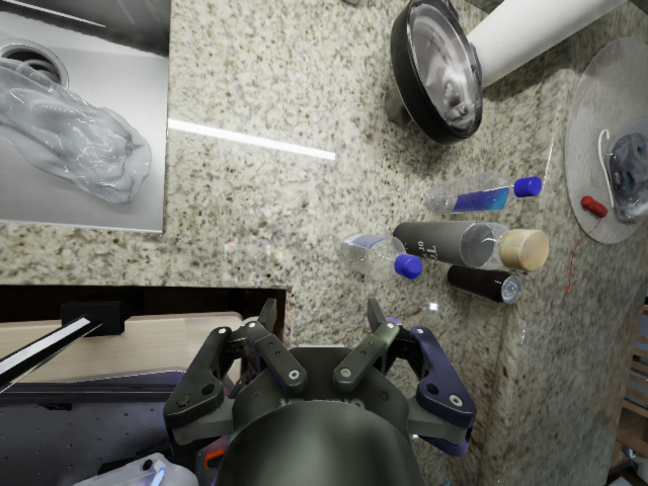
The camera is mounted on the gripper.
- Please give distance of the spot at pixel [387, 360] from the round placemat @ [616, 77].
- About 752 millimetres.
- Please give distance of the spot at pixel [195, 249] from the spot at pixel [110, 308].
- About 191 millimetres.
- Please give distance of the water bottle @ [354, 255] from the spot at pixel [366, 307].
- About 169 millimetres.
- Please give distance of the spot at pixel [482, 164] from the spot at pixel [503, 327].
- About 386 millimetres.
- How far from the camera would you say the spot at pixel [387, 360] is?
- About 141 millimetres.
